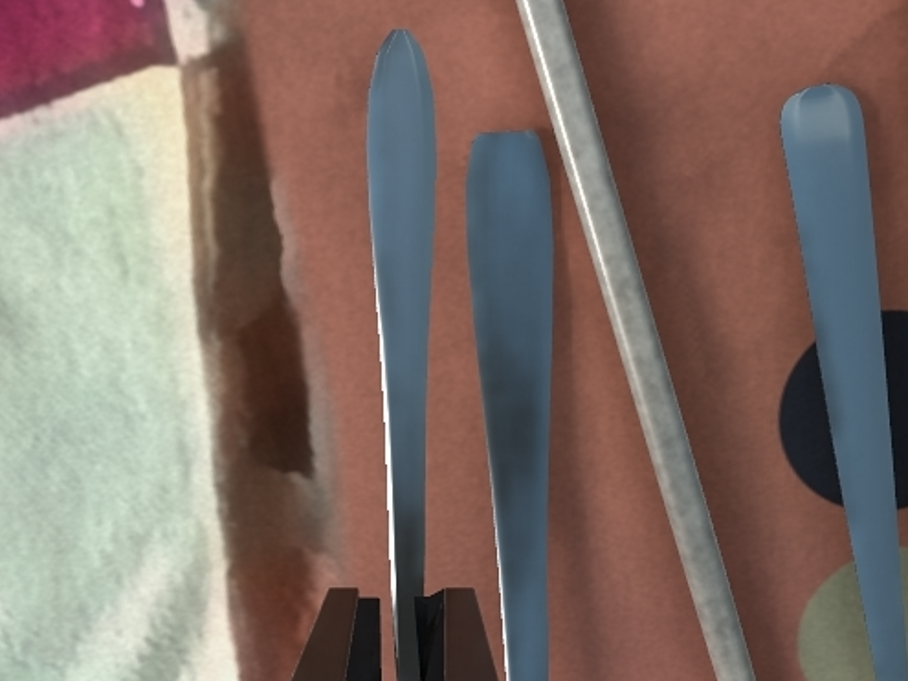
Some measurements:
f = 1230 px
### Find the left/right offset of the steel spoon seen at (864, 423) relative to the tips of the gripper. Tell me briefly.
Should be 7.7 cm to the right.

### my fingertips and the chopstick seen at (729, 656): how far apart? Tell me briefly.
Close to 7.4 cm.

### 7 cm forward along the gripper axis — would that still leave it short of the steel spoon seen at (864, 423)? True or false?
false

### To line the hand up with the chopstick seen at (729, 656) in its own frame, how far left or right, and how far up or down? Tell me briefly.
Shift 5.7 cm to the right and 1.8 cm down.

